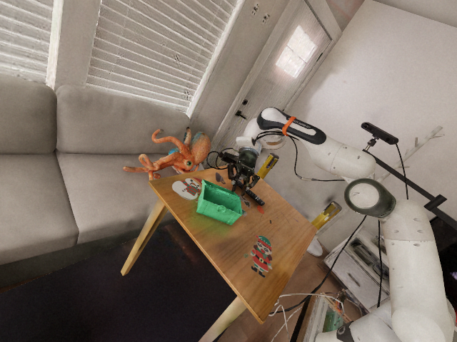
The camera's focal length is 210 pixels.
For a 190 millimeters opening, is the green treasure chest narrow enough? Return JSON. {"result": true}
